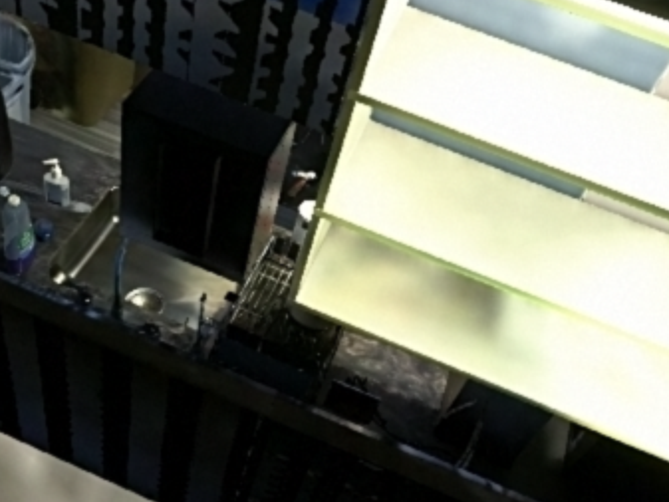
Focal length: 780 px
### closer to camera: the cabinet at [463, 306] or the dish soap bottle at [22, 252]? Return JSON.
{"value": "cabinet"}

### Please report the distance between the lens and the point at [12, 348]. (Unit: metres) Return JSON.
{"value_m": 2.25}

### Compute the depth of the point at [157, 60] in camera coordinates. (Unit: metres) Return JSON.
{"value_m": 1.32}

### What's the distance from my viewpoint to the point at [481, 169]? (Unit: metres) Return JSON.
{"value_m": 1.64}

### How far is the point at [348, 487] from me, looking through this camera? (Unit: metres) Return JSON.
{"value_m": 2.15}

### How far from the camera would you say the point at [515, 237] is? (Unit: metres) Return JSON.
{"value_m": 1.53}

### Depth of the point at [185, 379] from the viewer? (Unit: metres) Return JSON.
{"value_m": 2.02}

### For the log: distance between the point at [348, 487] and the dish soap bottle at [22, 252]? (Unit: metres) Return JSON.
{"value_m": 1.10}

